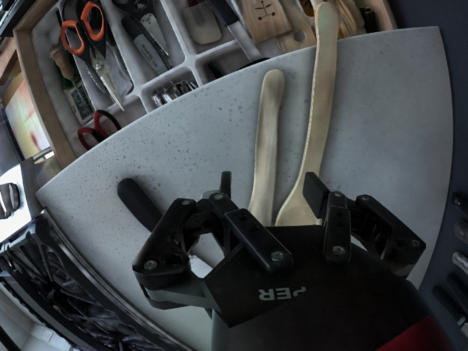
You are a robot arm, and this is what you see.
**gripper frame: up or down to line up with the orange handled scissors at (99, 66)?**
up

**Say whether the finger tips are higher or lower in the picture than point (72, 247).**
higher

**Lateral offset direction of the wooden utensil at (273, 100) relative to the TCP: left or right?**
right

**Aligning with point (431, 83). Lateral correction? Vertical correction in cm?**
right by 22.9 and up by 11.3

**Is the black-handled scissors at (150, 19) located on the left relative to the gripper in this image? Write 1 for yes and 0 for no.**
1

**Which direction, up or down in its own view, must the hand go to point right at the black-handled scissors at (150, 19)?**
up

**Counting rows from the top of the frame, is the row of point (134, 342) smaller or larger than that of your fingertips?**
larger

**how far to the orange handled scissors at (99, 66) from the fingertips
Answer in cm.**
31.5

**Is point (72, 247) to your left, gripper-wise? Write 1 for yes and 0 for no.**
1

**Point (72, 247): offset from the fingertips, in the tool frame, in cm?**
left by 31.5, down by 16.0 and forward by 5.4

